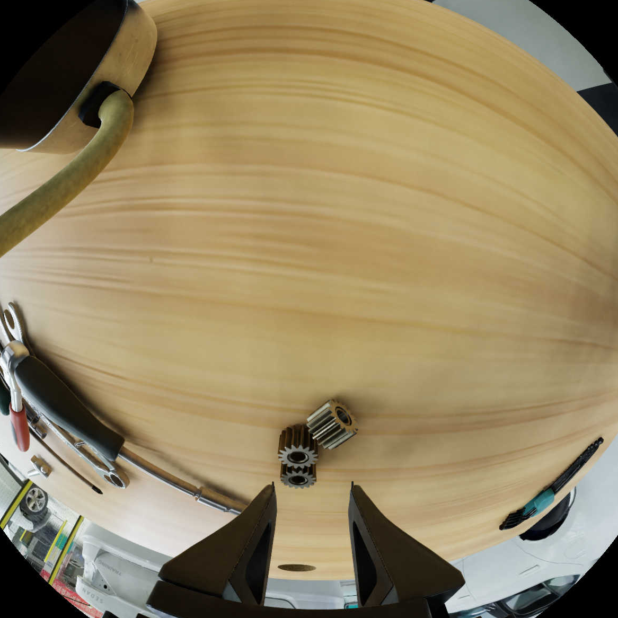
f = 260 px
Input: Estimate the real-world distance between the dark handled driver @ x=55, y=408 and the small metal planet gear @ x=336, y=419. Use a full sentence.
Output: The real-world distance between the dark handled driver @ x=55, y=408 and the small metal planet gear @ x=336, y=419 is approximately 15.7cm.
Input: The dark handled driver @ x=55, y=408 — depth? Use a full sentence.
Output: The camera is separated from the dark handled driver @ x=55, y=408 by 9.2cm.
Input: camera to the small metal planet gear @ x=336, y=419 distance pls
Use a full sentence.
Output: The z-distance from the camera to the small metal planet gear @ x=336, y=419 is 9.5cm.
